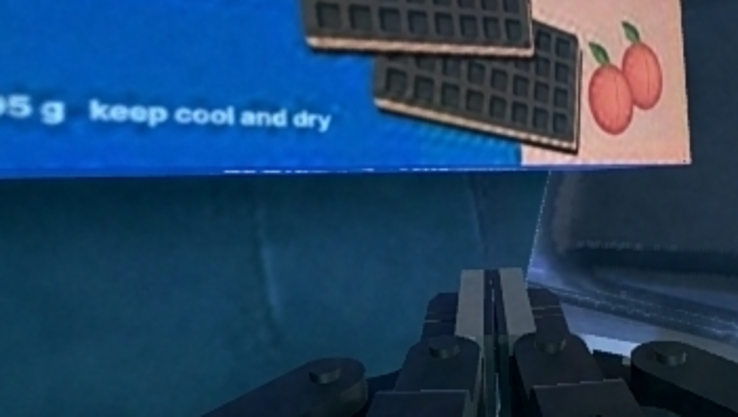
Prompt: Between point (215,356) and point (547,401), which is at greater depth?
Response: point (215,356)

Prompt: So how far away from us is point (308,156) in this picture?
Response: approximately 14.5 cm

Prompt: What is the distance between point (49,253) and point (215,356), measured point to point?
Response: approximately 4.6 cm

